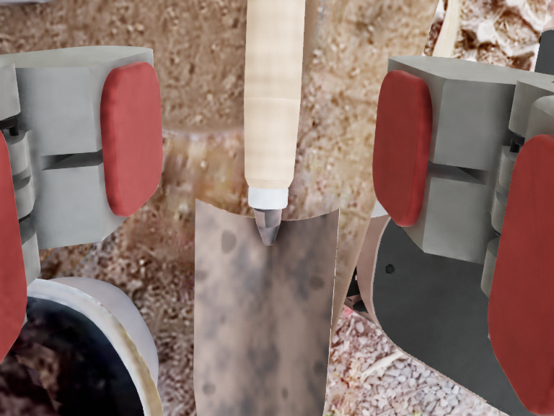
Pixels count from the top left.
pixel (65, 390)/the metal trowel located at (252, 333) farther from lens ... The metal trowel located at (252, 333)
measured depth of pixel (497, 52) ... 51.3 cm
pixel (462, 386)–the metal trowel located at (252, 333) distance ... 62.1 cm
